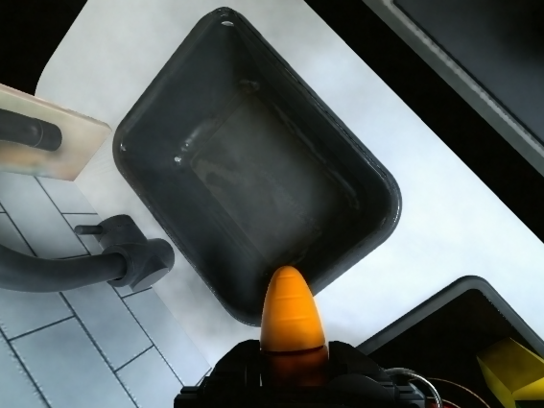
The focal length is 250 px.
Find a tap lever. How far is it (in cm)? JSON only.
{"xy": [117, 219], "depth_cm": 21.1}
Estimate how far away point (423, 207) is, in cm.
18.2
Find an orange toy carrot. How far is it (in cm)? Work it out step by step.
Pixel: (281, 316)
Endpoints: (292, 266), (292, 354)
Apparent size = 354 - 266 = 88 px
True size ≈ 4.6 cm
Distance = focal length · true size / apparent size = 250 · 4.6 / 88 = 13.1 cm
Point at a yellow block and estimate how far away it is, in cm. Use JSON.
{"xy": [522, 372], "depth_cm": 14.4}
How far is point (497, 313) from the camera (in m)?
0.172
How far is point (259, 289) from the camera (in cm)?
25.3
